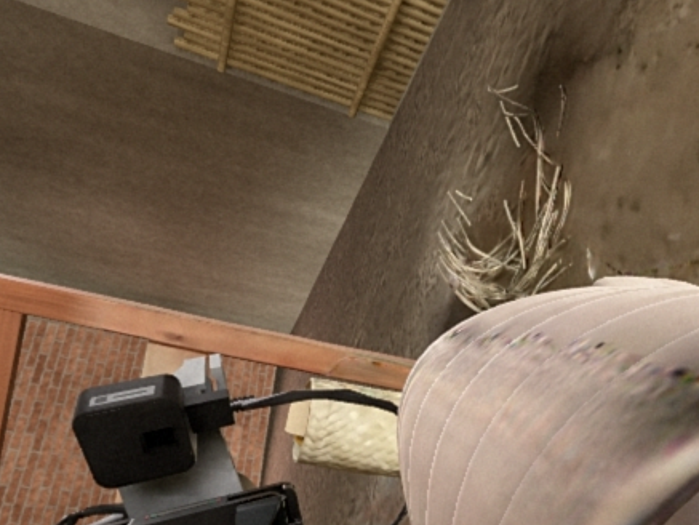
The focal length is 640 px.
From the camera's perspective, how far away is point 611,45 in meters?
1.375

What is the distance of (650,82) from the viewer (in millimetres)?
1194

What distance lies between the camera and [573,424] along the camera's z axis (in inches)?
2.67

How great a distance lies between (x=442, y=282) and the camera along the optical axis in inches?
80.57

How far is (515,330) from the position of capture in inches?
4.59

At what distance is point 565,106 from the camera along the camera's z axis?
151.3 cm

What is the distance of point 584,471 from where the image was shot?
0.058 m

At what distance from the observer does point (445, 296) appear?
199.0cm
